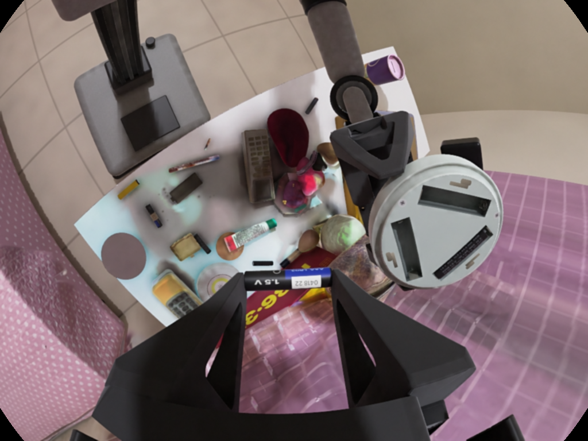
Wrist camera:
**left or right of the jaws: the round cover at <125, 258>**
Going by the photo, left.

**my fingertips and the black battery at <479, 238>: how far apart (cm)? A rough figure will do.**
12 centimetres, roughly.

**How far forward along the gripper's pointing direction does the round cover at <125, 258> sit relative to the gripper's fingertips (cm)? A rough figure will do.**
Approximately 19 centimetres.

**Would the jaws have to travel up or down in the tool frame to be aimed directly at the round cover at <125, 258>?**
You'd move down.

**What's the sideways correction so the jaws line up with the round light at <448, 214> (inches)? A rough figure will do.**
Close to 4 inches right.

